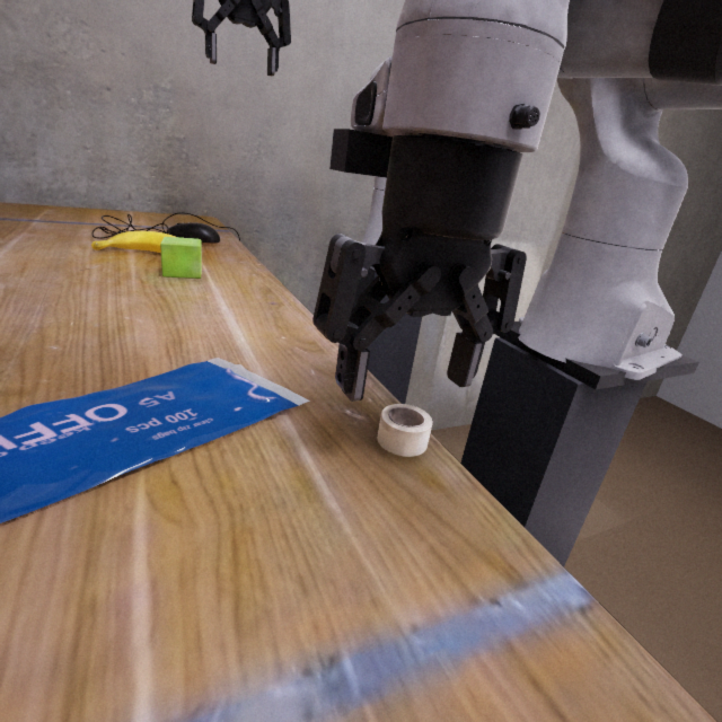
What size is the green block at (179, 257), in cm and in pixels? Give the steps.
Actual size ≈ 5.7 cm
Endpoints: (161, 257), (201, 257)
Size in the image = 201 - 161 = 40 px
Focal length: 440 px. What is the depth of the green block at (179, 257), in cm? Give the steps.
Depth = focal length × actual size / size in the image = 440 × 5.7 / 40 = 62.7 cm
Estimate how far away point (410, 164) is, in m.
0.23
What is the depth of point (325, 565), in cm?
23.3
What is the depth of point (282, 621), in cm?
20.2
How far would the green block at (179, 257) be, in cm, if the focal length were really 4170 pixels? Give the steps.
Depth = focal length × actual size / size in the image = 4170 × 5.7 / 40 = 594.2 cm
